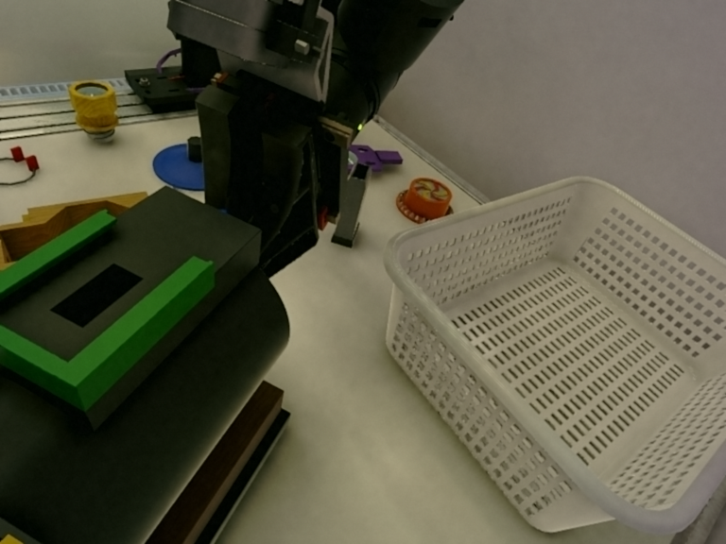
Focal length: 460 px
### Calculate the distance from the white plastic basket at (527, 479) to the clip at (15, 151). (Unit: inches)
23.2 inches

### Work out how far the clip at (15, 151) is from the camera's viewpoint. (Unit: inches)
19.6 inches

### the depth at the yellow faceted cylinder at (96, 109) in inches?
20.7 inches

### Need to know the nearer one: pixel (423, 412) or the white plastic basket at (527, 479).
The white plastic basket at (527, 479)

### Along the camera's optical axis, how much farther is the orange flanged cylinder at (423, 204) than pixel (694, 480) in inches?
12.1 inches

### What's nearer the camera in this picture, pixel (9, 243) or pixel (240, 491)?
Pixel (240, 491)

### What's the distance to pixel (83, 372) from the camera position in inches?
5.7 inches

